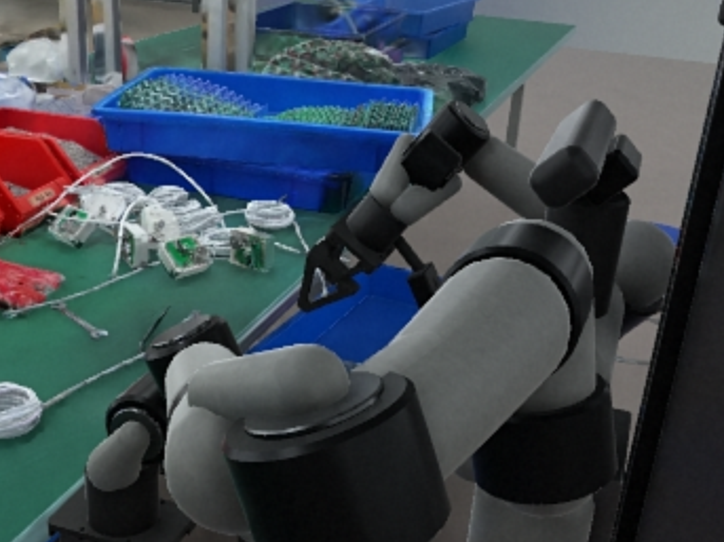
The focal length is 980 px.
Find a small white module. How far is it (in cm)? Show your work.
Position in the image: (182, 252)
Opposite edges: (160, 262), (208, 248)
Size in the image = sqrt((208 - 160)**2 + (262 - 248)**2) = 50 px
True size ~ 7.0 cm
Distance = focal length * true size / size in the image = 980 * 7.0 / 50 = 137.2 cm
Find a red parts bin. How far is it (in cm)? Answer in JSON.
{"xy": [49, 178], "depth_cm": 160.7}
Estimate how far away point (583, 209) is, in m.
0.711
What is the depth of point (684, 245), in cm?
68.5
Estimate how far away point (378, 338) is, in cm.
196.9
